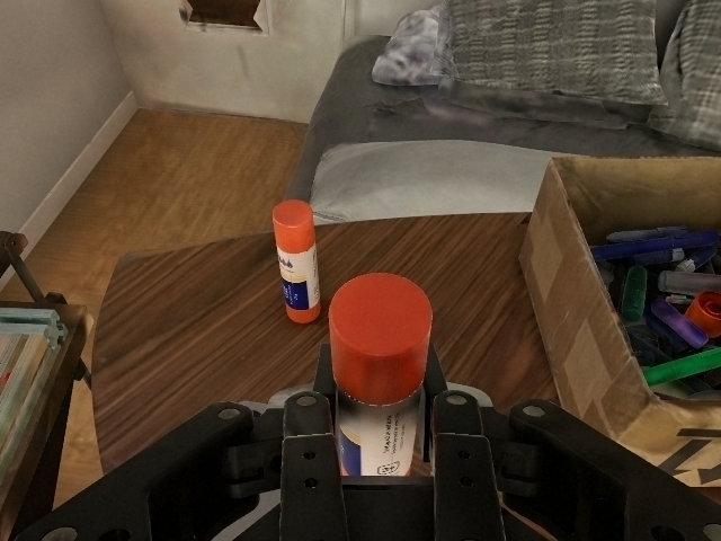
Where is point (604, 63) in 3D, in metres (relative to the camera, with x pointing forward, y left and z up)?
(1.271, -0.547, 0.464)

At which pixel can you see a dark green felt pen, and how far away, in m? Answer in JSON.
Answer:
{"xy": [634, 312], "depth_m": 0.387}

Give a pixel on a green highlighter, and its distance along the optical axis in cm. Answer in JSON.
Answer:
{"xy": [688, 369], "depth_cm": 35.9}

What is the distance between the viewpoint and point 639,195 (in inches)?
16.96

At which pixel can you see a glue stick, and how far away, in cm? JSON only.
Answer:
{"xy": [297, 302], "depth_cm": 41.9}

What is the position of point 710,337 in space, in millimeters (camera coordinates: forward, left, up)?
(386, -239, -46)

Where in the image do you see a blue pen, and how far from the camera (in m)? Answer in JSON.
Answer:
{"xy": [699, 239], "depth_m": 0.437}

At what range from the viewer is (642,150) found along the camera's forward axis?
1434mm

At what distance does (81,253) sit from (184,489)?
1.980 meters

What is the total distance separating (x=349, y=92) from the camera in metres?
1.608

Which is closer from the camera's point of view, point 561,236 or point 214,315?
point 561,236

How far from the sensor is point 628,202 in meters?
0.436

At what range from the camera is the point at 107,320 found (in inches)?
17.34

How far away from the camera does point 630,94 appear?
4.214ft

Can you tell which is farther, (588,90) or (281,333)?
(588,90)

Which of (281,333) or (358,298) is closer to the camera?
(358,298)

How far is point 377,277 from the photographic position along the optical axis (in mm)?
151

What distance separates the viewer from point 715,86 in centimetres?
134.8

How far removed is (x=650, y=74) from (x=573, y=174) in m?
1.072

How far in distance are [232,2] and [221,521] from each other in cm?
176.3

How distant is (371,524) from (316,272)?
1.004 ft
